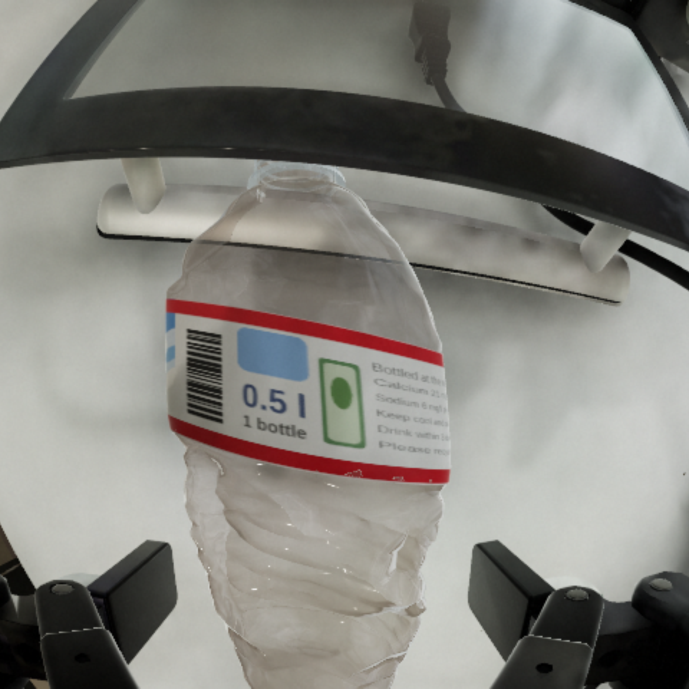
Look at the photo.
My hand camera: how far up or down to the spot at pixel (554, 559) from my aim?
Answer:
Down by 0.022 metres.
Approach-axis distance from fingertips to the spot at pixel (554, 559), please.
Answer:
Roughly 0.029 metres.
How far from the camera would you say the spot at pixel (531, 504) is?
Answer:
Roughly 0.143 metres.
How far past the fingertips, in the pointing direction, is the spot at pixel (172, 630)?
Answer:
Roughly 0.027 metres.
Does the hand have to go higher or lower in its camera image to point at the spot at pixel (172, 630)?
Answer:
Down.
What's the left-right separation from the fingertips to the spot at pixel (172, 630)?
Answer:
Left by 0.064 metres.
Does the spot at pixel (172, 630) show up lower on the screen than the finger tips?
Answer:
Yes.
